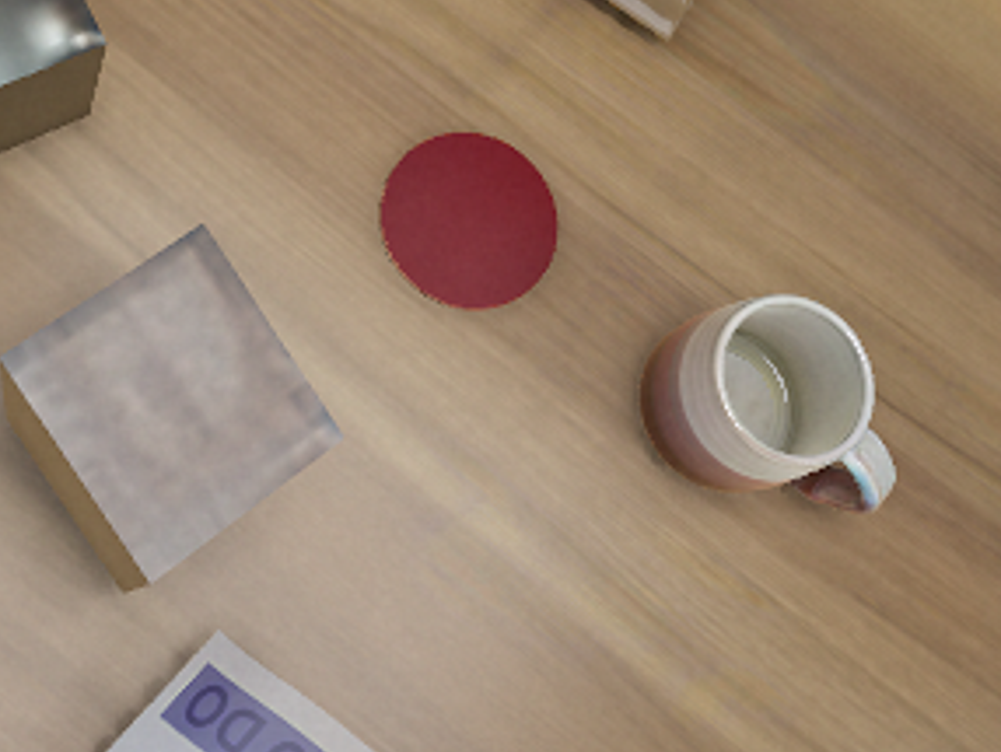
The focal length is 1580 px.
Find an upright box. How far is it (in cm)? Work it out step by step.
Location: (141, 372)
Edges: (89, 297), (237, 519)
Apparent size = sqrt((237 - 89)^2 + (519 - 297)^2) = 267 px
True size ≈ 9.4 cm
Depth = focal length * true size / apparent size = 1580 * 9.4 / 267 = 55.6 cm
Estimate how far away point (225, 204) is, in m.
0.734
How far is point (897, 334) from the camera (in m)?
0.771
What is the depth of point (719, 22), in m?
0.802
